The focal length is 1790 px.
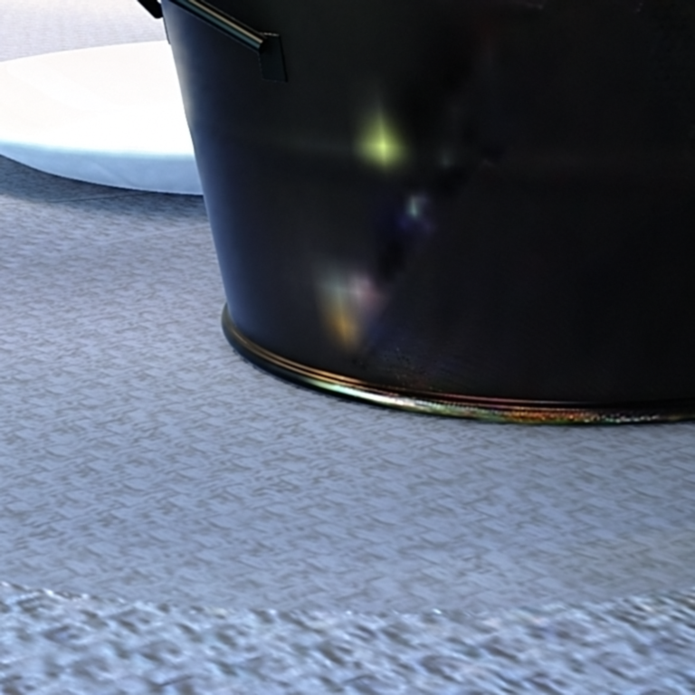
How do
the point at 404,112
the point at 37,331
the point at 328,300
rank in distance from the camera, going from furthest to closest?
the point at 37,331 > the point at 328,300 > the point at 404,112

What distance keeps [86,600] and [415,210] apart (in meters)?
0.091

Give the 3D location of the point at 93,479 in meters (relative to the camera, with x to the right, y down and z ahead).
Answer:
(-0.040, 0.021, 0.282)

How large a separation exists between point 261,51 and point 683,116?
7.0 centimetres

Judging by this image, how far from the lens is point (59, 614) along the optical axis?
234 mm

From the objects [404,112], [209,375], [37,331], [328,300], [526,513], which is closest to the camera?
[526,513]

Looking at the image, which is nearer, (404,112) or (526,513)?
(526,513)

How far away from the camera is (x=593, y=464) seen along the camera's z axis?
283 mm

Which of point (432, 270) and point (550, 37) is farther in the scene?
point (432, 270)

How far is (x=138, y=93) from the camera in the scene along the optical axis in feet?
2.091

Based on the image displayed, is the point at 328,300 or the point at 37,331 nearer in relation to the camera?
the point at 328,300

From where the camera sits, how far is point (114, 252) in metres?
0.428

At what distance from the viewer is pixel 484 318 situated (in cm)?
29.7

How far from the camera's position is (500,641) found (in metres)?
0.224

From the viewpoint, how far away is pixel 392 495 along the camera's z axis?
27.2 centimetres

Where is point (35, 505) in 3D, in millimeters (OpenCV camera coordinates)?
(-47, 24, 271)

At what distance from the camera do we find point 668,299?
293 millimetres

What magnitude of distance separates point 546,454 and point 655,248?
1.48 inches

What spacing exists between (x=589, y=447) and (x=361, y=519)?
47 millimetres

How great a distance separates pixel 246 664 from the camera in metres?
0.219

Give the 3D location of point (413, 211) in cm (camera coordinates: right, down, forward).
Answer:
(1.1, -2.2, 29.3)

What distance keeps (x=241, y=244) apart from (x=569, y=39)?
82 mm

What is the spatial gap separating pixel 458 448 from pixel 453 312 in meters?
0.023
